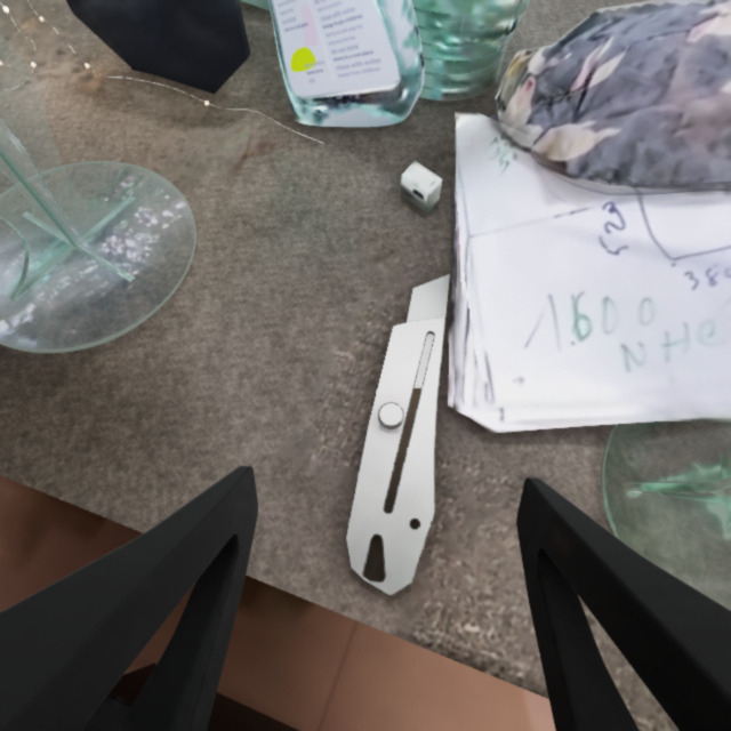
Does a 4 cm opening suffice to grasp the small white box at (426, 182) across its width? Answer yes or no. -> yes
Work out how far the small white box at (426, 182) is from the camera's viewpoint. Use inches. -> roughly 12.0 in
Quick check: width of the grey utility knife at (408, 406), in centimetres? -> roughly 3.6 cm
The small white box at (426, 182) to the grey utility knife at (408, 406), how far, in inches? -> roughly 5.9 in
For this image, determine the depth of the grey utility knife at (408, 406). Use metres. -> roughly 0.253 m
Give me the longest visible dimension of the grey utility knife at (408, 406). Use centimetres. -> roughly 17.4 cm
